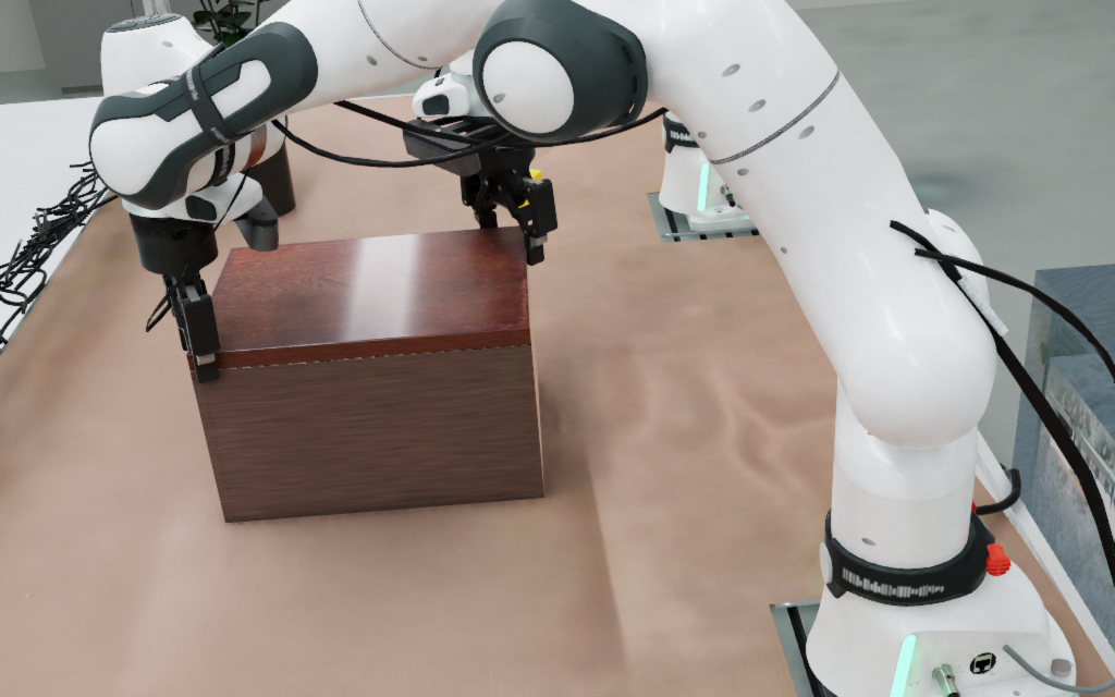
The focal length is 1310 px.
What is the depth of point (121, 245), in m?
2.097
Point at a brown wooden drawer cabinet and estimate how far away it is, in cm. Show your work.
Location: (355, 392)
Edge pixels: (193, 388), (535, 361)
Size in the image = √((535 - 193)² + (388 - 361)²) = 343 px
True size ≈ 34.8 cm
Distance = focal length · true size / size in the image = 1310 · 34.8 / 343 = 132.9 cm
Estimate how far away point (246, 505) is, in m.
1.402
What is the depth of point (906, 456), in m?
1.005
